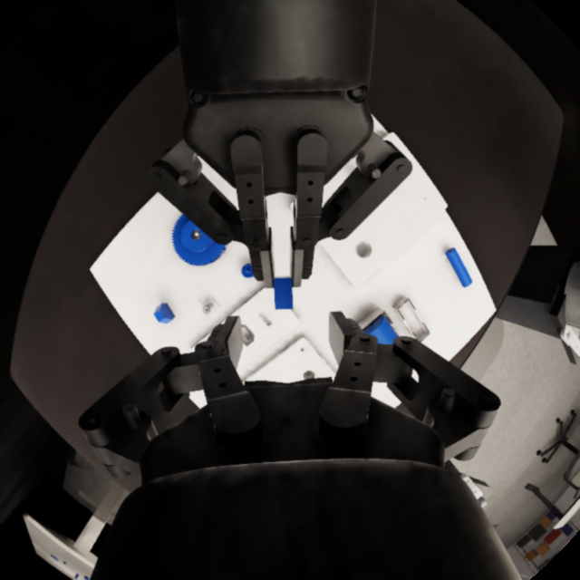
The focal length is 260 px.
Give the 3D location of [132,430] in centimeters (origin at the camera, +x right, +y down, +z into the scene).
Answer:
(-5.1, 4.6, 6.5)

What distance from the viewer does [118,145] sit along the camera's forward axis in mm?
245

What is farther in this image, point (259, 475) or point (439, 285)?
point (439, 285)

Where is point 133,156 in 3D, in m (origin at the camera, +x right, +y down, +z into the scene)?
(-0.192, -0.164, 0.249)

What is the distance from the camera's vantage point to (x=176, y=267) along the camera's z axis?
0.262m

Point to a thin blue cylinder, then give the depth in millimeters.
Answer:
(459, 266), 258 millimeters

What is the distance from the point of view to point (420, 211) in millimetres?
249

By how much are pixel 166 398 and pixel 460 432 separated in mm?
115

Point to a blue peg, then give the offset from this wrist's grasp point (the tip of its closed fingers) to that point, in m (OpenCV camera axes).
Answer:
[281, 285], offset (-0.003, -0.028, 0.015)

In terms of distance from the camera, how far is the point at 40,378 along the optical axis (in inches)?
11.00

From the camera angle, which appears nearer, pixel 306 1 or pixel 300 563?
pixel 300 563

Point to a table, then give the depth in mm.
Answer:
[108, 507], 767 mm

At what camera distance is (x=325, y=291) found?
0.270 m

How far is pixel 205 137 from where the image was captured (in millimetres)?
92

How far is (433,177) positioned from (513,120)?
9.80 inches

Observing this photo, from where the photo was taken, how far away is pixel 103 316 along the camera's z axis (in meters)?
0.271

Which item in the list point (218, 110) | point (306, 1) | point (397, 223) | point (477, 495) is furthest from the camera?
point (477, 495)

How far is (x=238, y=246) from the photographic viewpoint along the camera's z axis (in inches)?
10.30

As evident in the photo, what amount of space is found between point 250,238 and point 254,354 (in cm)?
16.3

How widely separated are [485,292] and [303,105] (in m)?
0.329
